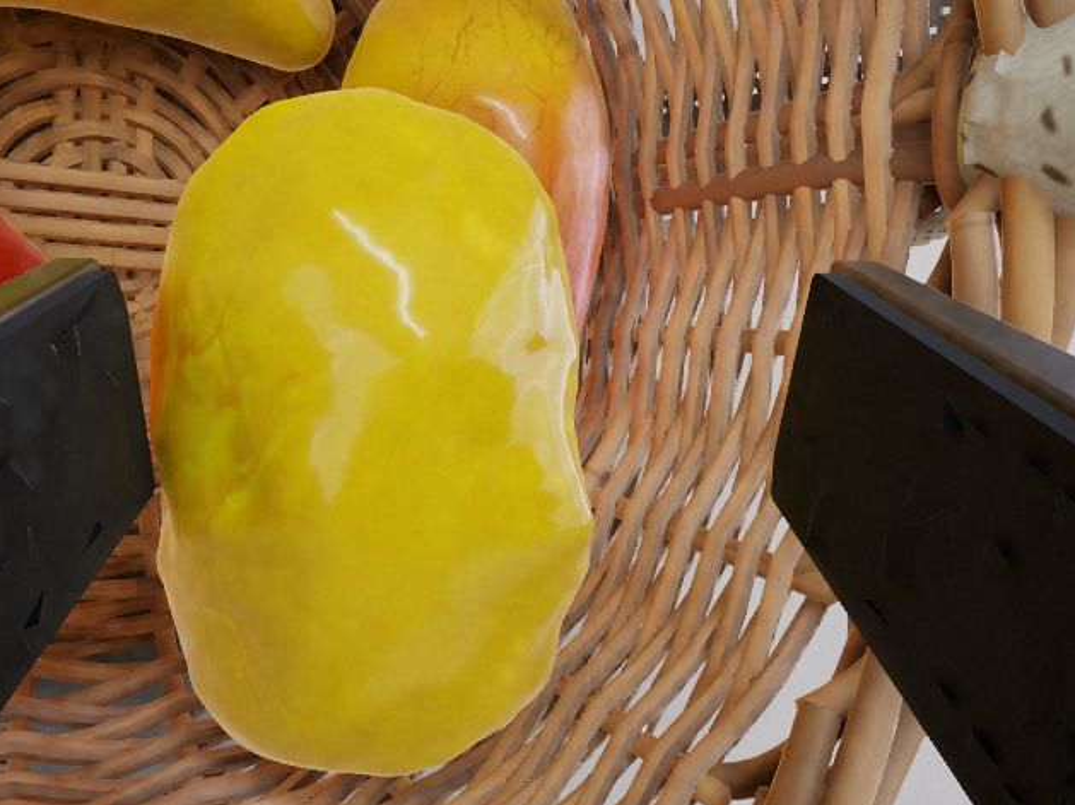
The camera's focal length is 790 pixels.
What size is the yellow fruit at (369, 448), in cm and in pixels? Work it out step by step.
Physical size ≈ 7.0 cm
Endpoints: (346, 89), (390, 775)
Size in pixels = √((390 - 346)² + (775 - 89)²) = 687 px
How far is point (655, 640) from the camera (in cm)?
11.0
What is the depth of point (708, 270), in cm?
12.7
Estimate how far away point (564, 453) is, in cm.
8.2
